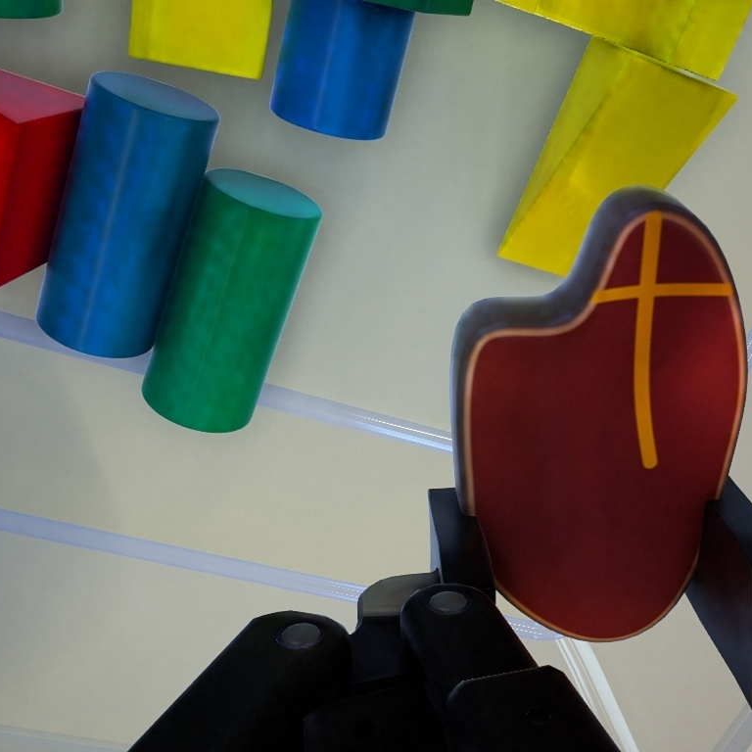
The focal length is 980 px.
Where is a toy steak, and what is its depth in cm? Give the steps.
Position in the image: (637, 333)
Edges: (450, 413), (742, 413)
Span in pixels = 742 - 450 = 292 px
Actual span ≈ 4.4 cm
Depth = focal length * actual span / span in pixels = 980 * 4.4 / 292 = 14.8 cm
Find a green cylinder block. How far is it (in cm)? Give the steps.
Position in the image: (223, 306)
Edges: (190, 428), (268, 178)
Span in pixels = sqrt((268 - 190)^2 + (428 - 178)^2) = 262 px
Actual span ≈ 6.4 cm
Depth = focal length * actual span / span in pixels = 980 * 6.4 / 262 = 23.9 cm
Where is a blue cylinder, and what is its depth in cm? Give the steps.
Position in the image: (138, 133)
Edges: (91, 355), (159, 82)
Span in pixels = sqrt((159 - 91)^2 + (355 - 82)^2) = 281 px
Actual span ≈ 6.4 cm
Depth = focal length * actual span / span in pixels = 980 * 6.4 / 281 = 22.3 cm
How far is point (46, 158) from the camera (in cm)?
21.1
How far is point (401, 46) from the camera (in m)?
0.213
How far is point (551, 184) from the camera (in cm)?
24.3
